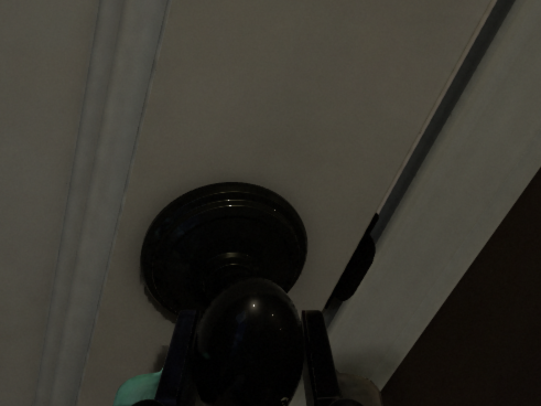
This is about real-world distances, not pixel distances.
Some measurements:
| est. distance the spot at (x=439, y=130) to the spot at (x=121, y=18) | 12.7 cm |
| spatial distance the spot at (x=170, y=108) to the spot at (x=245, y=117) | 2.5 cm |
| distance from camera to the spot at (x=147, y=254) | 15.5 cm |
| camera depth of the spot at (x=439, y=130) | 17.1 cm |
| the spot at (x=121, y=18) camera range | 12.7 cm |
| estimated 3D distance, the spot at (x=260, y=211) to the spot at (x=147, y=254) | 4.6 cm |
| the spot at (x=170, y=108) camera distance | 13.6 cm |
